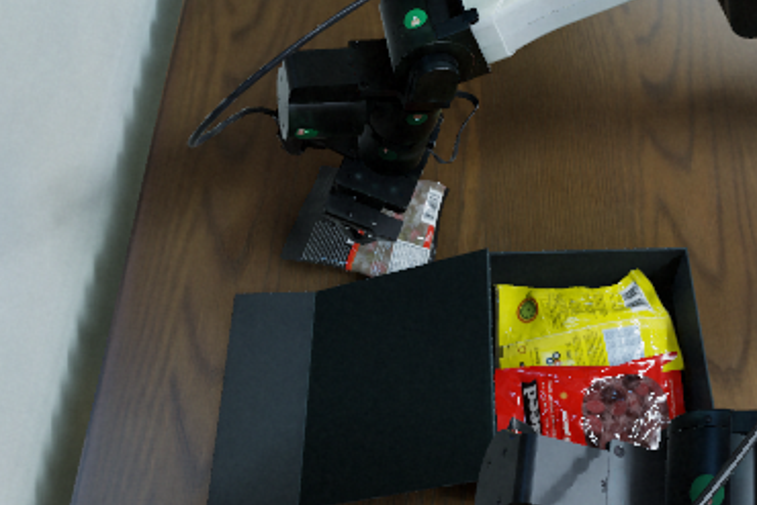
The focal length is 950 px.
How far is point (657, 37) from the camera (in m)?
1.11
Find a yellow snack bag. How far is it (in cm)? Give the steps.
Location: (594, 338)
Opposite edges: (495, 324), (671, 319)
Size in the image = √((671 - 495)² + (324 - 319)²) = 176 px
Physical size ≈ 16.0 cm
Distance from the camera = focal length · physical size / size in the image = 950 · 16.0 / 176 = 86.4 cm
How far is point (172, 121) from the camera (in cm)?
102.3
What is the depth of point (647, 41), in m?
1.10
